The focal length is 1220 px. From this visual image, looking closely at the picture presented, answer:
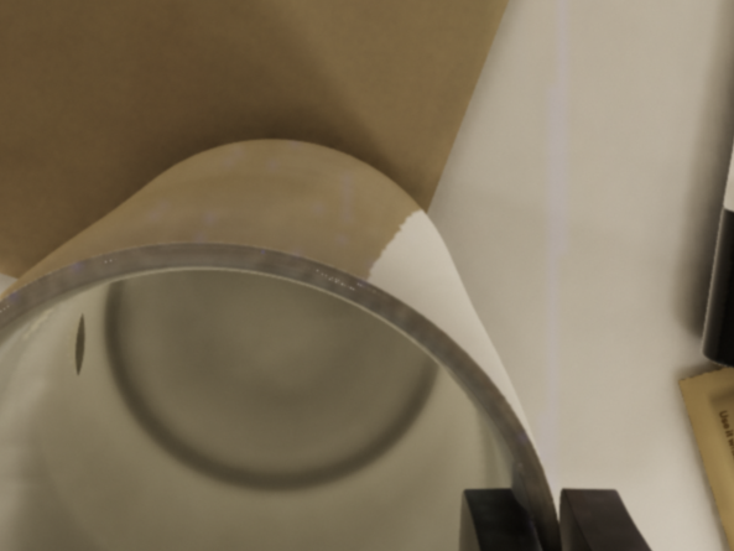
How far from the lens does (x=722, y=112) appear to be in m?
0.29

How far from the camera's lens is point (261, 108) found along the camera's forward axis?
0.28 metres

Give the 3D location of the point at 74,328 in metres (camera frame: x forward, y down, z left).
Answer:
(0.237, 0.010, 0.057)

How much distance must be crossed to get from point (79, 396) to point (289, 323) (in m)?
0.05

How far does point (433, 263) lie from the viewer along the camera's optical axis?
194 millimetres

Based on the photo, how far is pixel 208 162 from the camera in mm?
229

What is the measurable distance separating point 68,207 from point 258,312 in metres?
0.05

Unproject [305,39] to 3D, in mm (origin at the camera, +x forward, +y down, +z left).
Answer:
(275, -53, 14)

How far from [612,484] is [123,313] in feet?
0.42

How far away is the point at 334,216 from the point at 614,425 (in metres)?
0.15

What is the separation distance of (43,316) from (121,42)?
9.6 cm

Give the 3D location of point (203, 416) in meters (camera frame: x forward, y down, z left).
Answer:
(0.274, 0.032, 0.037)

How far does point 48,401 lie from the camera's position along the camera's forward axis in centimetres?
22.2

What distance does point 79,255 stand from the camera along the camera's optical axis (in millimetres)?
151

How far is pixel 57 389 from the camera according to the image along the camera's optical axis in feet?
0.75

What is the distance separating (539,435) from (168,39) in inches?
5.09

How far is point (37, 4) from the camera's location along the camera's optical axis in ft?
0.89

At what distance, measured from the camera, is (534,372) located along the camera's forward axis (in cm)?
29.8
